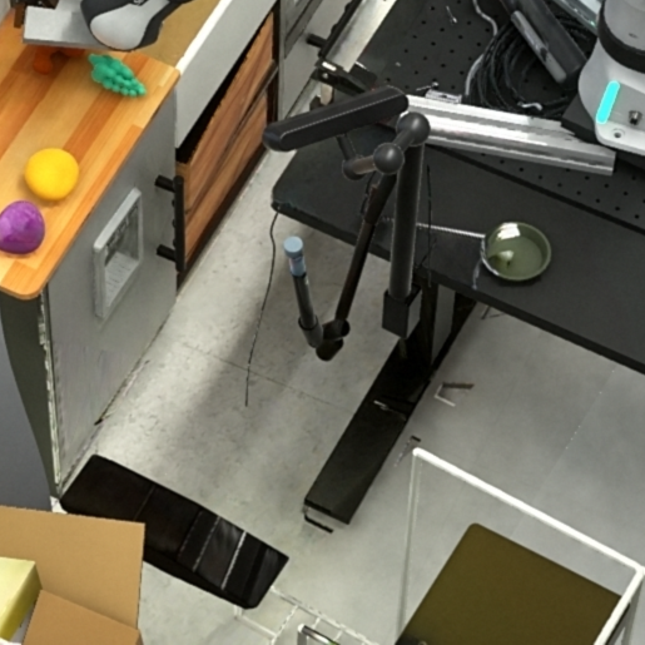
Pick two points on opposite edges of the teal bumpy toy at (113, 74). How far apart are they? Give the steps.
Real size: about 8.5 cm
Edge pixels: (88, 57), (144, 95)
Apparent size = sqrt((144 - 88)^2 + (95 - 57)^2) = 68 px
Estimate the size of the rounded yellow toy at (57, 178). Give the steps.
Real size: about 6.6 cm
Edge pixels: (33, 155), (71, 192)
Apparent size = sqrt((71 - 33)^2 + (192 - 155)^2) = 53 px
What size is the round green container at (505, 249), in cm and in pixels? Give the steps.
Real size: about 8.2 cm
Edge pixels: (481, 251), (551, 251)
Apparent size = 551 - 481 = 70 px
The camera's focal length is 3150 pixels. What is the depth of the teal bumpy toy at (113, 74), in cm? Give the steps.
Depth = focal length * real size / apparent size = 3150 * 8.5 / 68 = 393.8 cm
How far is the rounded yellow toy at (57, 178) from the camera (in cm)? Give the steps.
Depth = focal length * real size / apparent size = 3150 * 6.6 / 53 = 392.3 cm
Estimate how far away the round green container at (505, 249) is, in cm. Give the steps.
Depth = focal length * real size / apparent size = 3150 * 8.2 / 70 = 369.0 cm
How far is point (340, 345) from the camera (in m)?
3.614
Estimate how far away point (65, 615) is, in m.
3.266
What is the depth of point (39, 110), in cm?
399.5
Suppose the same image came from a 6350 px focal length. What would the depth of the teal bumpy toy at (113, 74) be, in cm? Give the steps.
Depth = focal length * real size / apparent size = 6350 * 8.5 / 68 = 793.8 cm
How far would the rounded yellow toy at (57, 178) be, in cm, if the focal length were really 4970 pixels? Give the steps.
Depth = focal length * real size / apparent size = 4970 * 6.6 / 53 = 618.9 cm
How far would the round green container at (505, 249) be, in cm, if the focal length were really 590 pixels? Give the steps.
Depth = focal length * real size / apparent size = 590 * 8.2 / 70 = 69.1 cm
